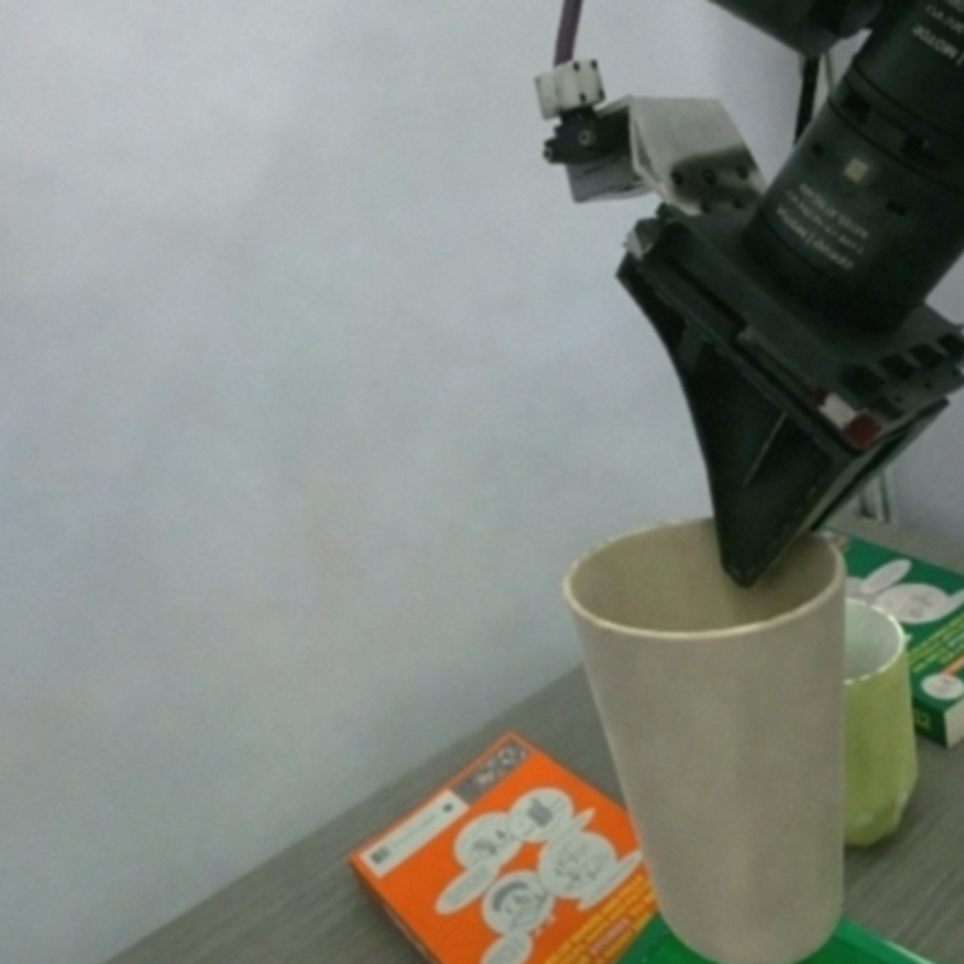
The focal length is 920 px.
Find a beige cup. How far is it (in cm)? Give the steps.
Location: (670, 657)
Endpoints: (608, 743), (843, 743)
Span in the image = 843 − 608 = 235 px
True span ≈ 7.1 cm
Distance from the camera = focal length × true span ÷ span in the image = 920 × 7.1 ÷ 235 = 27.8 cm
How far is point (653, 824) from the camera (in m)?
0.29
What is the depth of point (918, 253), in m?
0.25
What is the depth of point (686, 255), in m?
0.28
